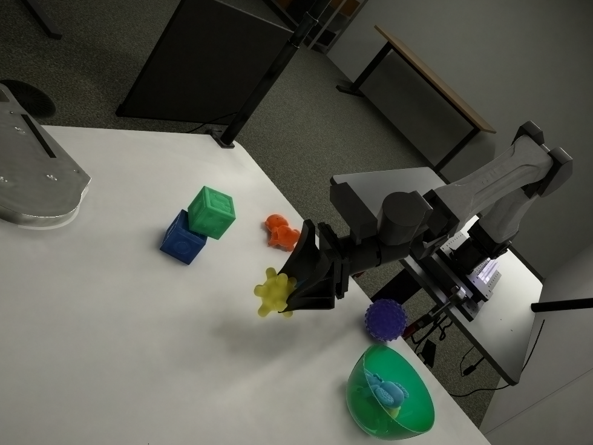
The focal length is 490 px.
true distance the green cube @ x=216, y=210 to the purple ball @ x=377, y=316 - 39.8 centimeters.
the spot at x=515, y=295 compared to the spot at x=224, y=9, nearer - The spot at x=515, y=295.
the spot at x=286, y=368–the spot at x=5, y=197 distance - 46.4 centimeters.
depth reading for the spot at x=5, y=197 - 62.5 centimeters.
depth gap the purple ball @ x=377, y=316 vs the green cube @ x=216, y=210 - 20.0 centimeters.
